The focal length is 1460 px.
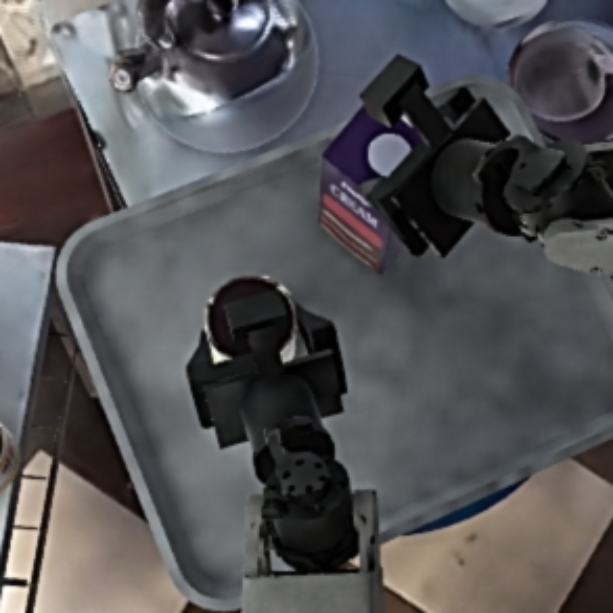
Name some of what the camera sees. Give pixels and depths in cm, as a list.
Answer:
- steel kettle (279, 86): 143.6 cm

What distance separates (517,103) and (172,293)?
1.173ft

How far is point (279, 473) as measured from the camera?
41.62 inches

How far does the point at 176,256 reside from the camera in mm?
1314

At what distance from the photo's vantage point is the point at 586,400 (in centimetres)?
128.0

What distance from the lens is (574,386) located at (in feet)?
4.21

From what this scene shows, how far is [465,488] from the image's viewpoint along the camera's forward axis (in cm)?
125.1

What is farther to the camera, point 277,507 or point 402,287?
point 402,287

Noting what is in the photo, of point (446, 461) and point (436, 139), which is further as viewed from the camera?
point (446, 461)

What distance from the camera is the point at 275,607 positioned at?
3.382 ft

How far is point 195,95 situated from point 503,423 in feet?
1.44

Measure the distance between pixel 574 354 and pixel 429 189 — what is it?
319mm

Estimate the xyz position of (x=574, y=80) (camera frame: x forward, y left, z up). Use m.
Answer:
(1.459, -0.271, 0.229)

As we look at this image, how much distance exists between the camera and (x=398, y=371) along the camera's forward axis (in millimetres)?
1288

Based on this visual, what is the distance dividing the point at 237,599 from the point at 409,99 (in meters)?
0.46

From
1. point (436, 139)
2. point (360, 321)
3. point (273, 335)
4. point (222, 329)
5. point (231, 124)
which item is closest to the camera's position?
point (436, 139)

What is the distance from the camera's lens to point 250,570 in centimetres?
105.1

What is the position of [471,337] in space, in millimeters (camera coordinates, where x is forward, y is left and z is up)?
(1295, -146, -28)
